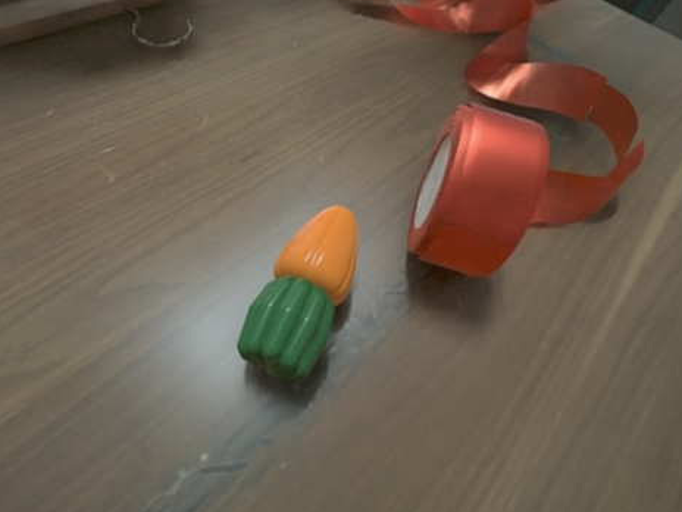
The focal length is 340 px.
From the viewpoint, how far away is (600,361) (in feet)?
0.633

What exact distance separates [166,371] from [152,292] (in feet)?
0.137

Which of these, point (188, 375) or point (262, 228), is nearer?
point (188, 375)

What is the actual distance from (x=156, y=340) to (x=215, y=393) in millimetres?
39

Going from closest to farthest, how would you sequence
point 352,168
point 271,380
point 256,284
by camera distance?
point 271,380 → point 256,284 → point 352,168

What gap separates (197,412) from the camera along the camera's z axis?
0.157 m

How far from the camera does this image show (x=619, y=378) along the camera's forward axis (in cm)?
18.9

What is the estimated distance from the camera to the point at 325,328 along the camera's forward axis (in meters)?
0.152

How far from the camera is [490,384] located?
0.587ft

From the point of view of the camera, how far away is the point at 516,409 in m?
0.175

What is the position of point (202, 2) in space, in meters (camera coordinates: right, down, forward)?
(-0.133, -0.246, 0.318)

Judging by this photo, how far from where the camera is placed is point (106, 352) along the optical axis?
164 millimetres

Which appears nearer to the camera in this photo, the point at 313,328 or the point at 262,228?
the point at 313,328

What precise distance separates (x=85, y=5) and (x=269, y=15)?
0.150 meters

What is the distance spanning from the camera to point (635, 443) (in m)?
0.174

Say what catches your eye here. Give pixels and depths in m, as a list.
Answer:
- red orange ribbon [497, 172]: 0.142 m
- toy carrot [287, 343]: 0.141 m

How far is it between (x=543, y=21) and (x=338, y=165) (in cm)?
37.5

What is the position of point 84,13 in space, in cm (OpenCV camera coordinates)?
(-20.8, -19.8, 27.3)
